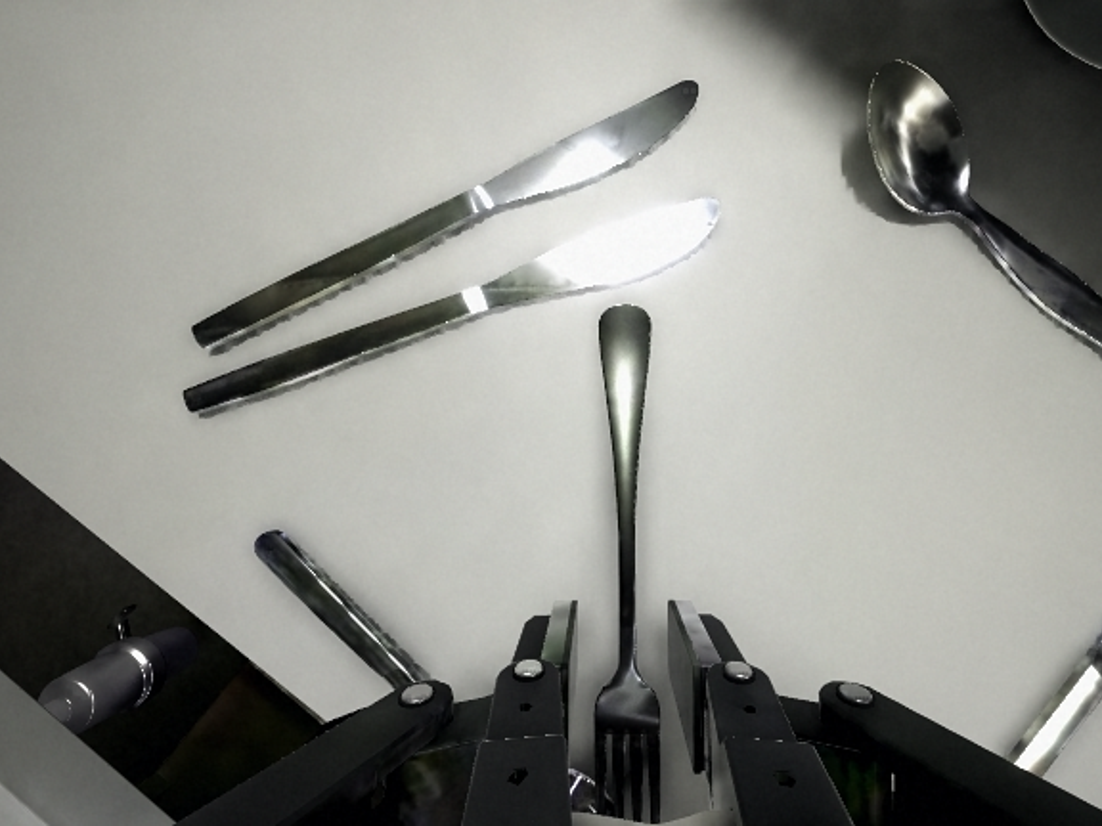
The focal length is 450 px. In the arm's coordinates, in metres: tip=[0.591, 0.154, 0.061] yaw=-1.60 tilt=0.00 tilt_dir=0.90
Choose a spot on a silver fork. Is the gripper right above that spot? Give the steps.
Silver fork: at (624, 700)
Going straight down, the gripper lands at: (620, 591)
Offset right in the image ≈ 0.001 m
Offset up in the image ≈ -0.041 m
Image right, in the arm's axes = (cos(yaw), sin(yaw)) = (cos(-1.60), sin(-1.60)) = (-0.029, -1.000)
Image up, in the arm's axes = (-sin(yaw), cos(yaw)) = (1.000, -0.029)
Move = offset right × image right + offset up × image up = 0.001 × (-0.029, -1.000) + (-0.041) × (1.000, -0.029) = (-0.041, 0.000) m
Goal = tip + move = (0.591, 0.154) + (-0.041, 0.000) = (0.550, 0.154) m
Length of the move = √((-0.041)² + 0.000²) = 0.041 m
Lined up (within 0.02 m)? 0.041 ≥ 0.02, so no
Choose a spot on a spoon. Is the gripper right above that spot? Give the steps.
Spoon: at (923, 140)
Going straight down, the gripper lands at: (620, 591)
Offset right in the image ≈ 0.115 m
Offset up in the image ≈ 0.168 m
Image right, in the arm's axes = (cos(yaw), sin(yaw)) = (cos(-1.60), sin(-1.60)) = (-0.029, -1.000)
Image up, in the arm's axes = (-sin(yaw), cos(yaw)) = (1.000, -0.029)
Move = offset right × image right + offset up × image up = 0.115 × (-0.029, -1.000) + 0.168 × (1.000, -0.029) = (0.165, -0.120) m
Goal = tip + move = (0.591, 0.154) + (0.165, -0.120) = (0.756, 0.034) m
Length of the move = √(0.165² + (-0.120)²) = 0.204 m
Lined up (within 0.02 m)? 0.204 ≥ 0.02, so no
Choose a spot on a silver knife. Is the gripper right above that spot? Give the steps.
Silver knife: at (276, 297)
Going straight down, the gripper lands at: (620, 591)
Offset right in the image ≈ -0.130 m
Offset up in the image ≈ 0.108 m
Image right, in the arm's axes = (cos(yaw), sin(yaw)) = (cos(-1.60), sin(-1.60)) = (-0.029, -1.000)
Image up, in the arm's axes = (-sin(yaw), cos(yaw)) = (1.000, -0.029)
Move = offset right × image right + offset up × image up = -0.130 × (-0.029, -1.000) + 0.108 × (1.000, -0.029) = (0.112, 0.127) m
Goal = tip + move = (0.591, 0.154) + (0.112, 0.127) = (0.703, 0.281) m
Length of the move = √(0.112² + 0.127²) = 0.169 m
Lined up (within 0.02 m)? 0.169 ≥ 0.02, so no
